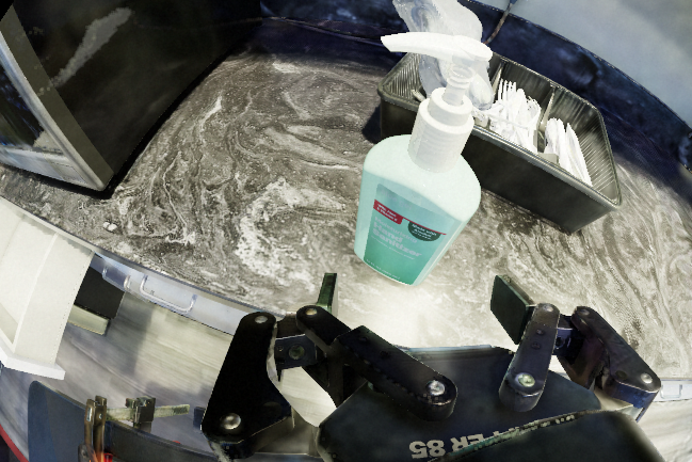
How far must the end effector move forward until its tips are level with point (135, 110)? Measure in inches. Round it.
7 inches
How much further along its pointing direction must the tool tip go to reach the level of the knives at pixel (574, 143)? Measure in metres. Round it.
0.21 metres
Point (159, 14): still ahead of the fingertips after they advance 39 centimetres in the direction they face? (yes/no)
No
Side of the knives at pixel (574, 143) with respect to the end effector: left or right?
Right
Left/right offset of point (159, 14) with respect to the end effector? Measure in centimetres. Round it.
29 centimetres to the left
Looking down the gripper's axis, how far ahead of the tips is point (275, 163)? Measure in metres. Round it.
0.18 metres
